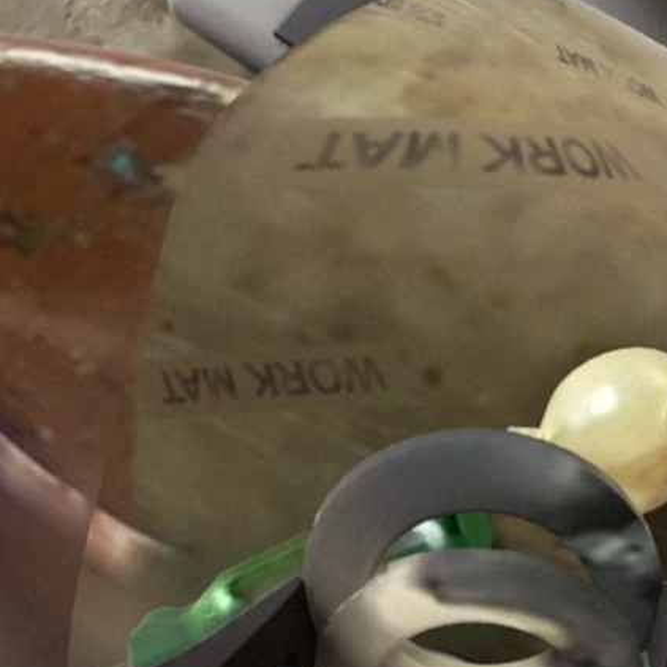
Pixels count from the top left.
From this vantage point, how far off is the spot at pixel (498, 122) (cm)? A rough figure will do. Its depth is about 14 centimeters.
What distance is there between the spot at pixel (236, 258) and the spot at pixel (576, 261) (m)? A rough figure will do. The distance is about 0.08 meters.
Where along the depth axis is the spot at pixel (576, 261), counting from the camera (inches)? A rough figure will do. Roughly 5 inches.
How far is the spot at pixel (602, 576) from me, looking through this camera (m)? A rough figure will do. Close to 0.09 meters.
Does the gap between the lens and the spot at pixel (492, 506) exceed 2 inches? yes
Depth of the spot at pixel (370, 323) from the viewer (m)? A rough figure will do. Depth: 0.16 meters.
